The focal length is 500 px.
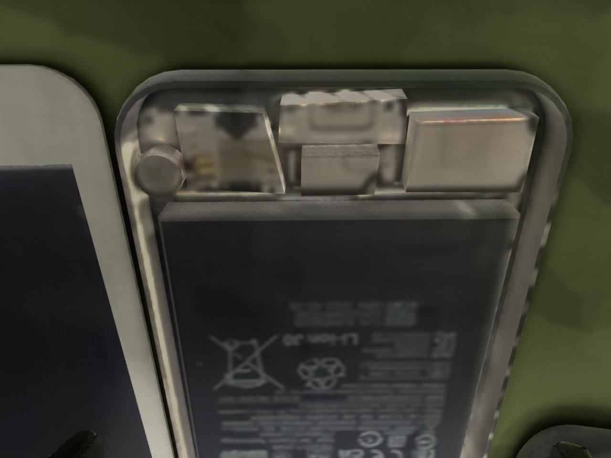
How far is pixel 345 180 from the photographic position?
0.274ft

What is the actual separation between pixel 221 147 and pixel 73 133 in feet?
0.082

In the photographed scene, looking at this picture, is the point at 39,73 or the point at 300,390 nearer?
the point at 39,73

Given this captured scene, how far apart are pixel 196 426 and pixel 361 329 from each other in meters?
0.045

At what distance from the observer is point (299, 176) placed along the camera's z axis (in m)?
0.089

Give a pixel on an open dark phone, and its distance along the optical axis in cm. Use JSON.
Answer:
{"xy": [371, 188], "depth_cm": 8.4}

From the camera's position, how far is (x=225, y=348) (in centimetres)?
9.9

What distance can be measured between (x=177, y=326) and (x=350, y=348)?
0.034m

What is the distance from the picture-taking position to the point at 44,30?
0.079m

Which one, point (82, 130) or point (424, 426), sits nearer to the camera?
point (82, 130)

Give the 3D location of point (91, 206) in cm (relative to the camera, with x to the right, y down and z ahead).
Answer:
(-3.8, -0.4, 9.0)

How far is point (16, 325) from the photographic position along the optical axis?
0.104m

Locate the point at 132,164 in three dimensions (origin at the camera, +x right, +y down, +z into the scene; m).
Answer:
(-0.029, -0.011, 0.084)

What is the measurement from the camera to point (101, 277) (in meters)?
0.097

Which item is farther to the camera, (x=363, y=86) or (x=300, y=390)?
(x=300, y=390)

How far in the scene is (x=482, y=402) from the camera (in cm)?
11.4

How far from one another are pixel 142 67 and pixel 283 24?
0.024 m

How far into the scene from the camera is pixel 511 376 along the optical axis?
0.115 meters
